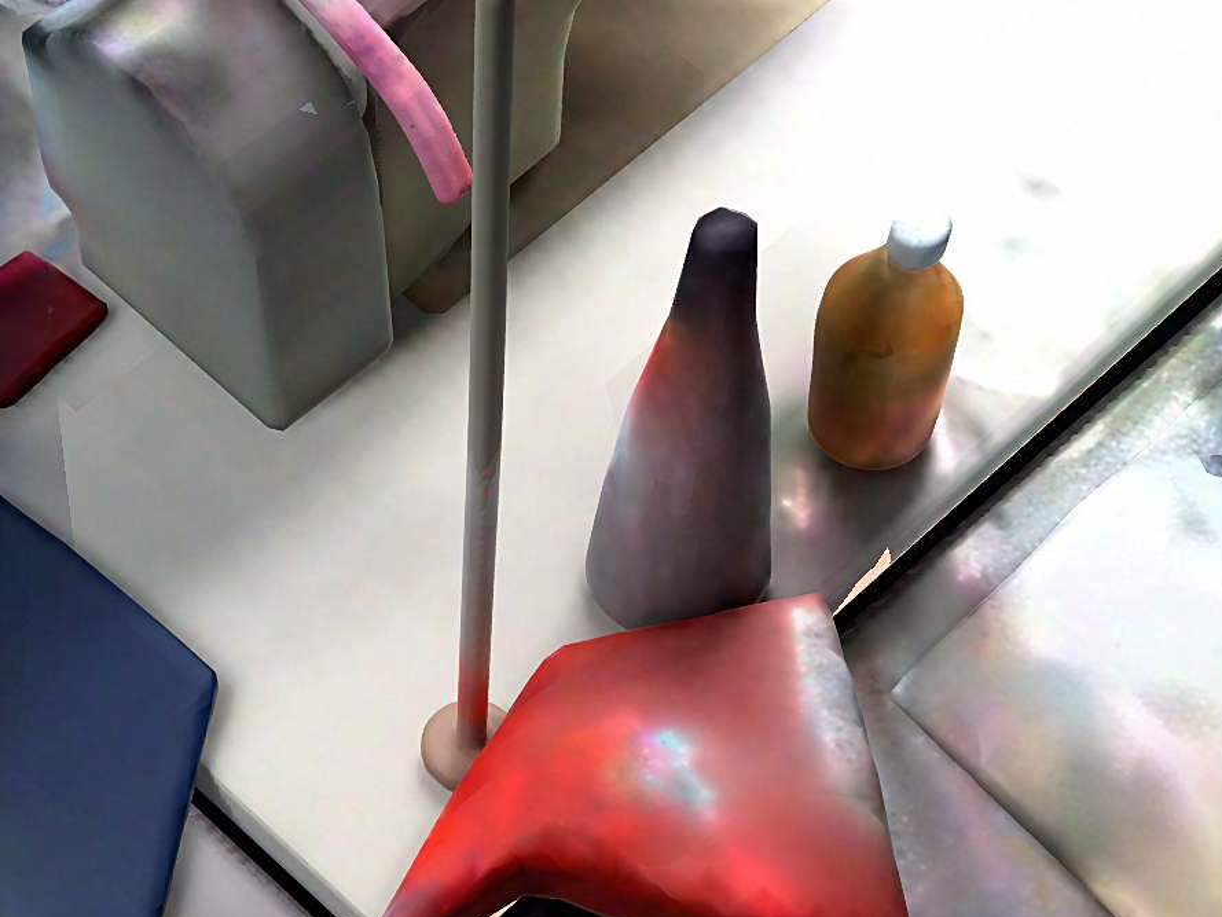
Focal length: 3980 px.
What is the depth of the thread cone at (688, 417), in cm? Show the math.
Real span ≈ 7.5 cm
Endpoints: (623, 417), (771, 417)
Span in the image = 771 - 623 = 148 px
Distance from the camera = focal length · real span / span in the image = 3980 · 7.5 / 148 = 201.7 cm
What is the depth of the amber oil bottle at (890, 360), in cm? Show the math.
Real span ≈ 7.5 cm
Endpoints: (813, 342), (949, 374)
Span in the image = √((949 - 813)² + (374 - 342)²) = 140 px
Distance from the camera = focal length · real span / span in the image = 3980 · 7.5 / 140 = 213.2 cm
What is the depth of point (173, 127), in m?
1.99
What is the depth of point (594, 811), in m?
2.00
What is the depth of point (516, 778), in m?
2.01
